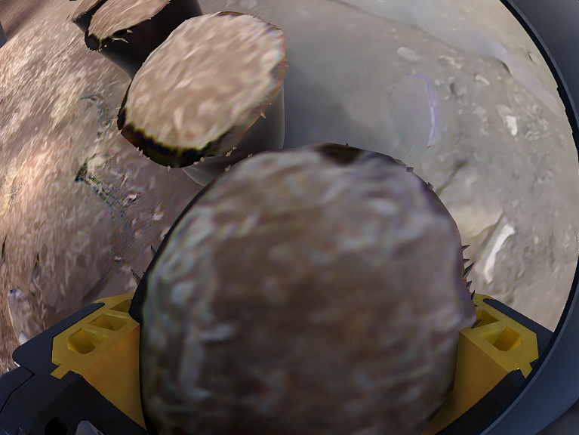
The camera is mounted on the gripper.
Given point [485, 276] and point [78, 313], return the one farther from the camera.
point [485, 276]
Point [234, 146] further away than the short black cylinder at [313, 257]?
yes
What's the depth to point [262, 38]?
4.3 inches
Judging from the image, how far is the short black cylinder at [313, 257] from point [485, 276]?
8.2 inches
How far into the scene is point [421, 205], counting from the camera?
2.5 inches
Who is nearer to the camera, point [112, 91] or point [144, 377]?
point [144, 377]
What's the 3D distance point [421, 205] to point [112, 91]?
12.9 inches
